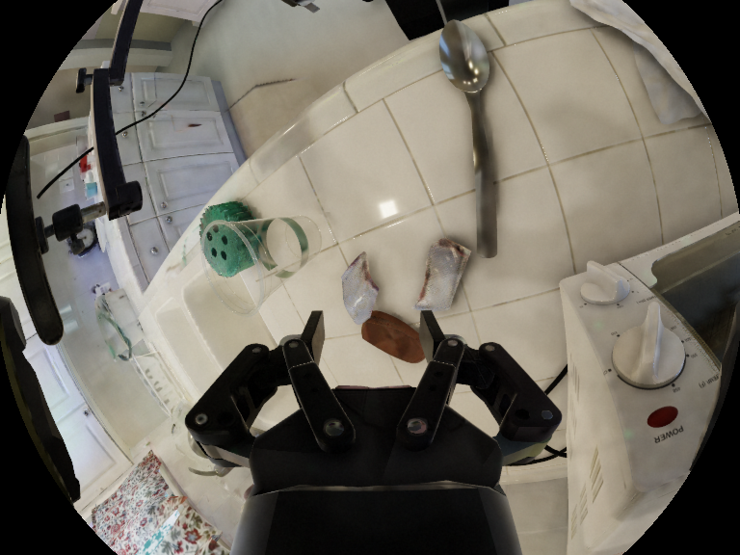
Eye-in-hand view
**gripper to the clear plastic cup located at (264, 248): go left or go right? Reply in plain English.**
Relative to the gripper, the clear plastic cup located at (264, 248) is on the left.

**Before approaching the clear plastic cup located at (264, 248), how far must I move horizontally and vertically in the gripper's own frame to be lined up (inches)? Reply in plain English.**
Aligning the claw with the clear plastic cup located at (264, 248) in the gripper frame takes 3.4 inches to the left and 1.6 inches up.

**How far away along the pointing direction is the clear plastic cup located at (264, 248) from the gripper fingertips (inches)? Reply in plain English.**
Only counting the approach direction, the clear plastic cup located at (264, 248) is forward of the fingertip plane by 1.6 inches.

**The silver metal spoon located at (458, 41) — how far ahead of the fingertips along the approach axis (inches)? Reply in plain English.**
To be level with the silver metal spoon located at (458, 41), the gripper must still advance 1.9 inches.

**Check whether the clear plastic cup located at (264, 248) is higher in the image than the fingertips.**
Yes.

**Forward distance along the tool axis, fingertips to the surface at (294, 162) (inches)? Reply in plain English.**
For the fingertips to be even with the surface at (294, 162), the arm must advance 5.5 inches.

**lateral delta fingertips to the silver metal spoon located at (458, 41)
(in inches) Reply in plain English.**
With respect to the gripper tips, the lateral displacement of the silver metal spoon located at (458, 41) is 2.8 inches to the right.

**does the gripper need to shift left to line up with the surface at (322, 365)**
Yes.

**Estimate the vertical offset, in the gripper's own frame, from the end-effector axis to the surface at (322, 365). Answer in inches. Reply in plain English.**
The up/down move of the end effector in its own frame that lines it up with the surface at (322, 365) is 6.6 inches down.

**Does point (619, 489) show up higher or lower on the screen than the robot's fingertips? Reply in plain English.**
In the photo, point (619, 489) appears lower than the robot's fingertips.

